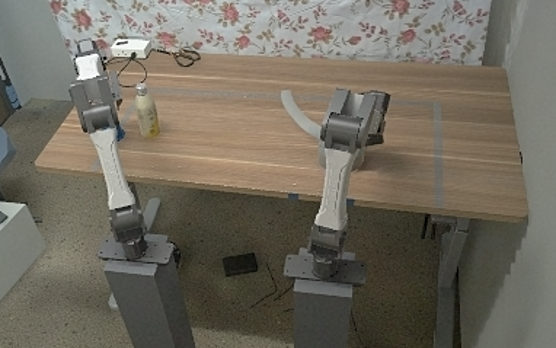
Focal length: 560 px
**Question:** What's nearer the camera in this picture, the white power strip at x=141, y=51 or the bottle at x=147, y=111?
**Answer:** the bottle

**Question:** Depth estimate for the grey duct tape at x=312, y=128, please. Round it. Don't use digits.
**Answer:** one hundred eighty-one centimetres

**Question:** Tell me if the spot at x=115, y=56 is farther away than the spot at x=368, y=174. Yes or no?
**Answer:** yes

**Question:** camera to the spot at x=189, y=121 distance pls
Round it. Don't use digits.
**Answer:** one hundred ninety centimetres

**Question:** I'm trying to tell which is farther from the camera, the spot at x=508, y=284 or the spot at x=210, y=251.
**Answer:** the spot at x=210, y=251

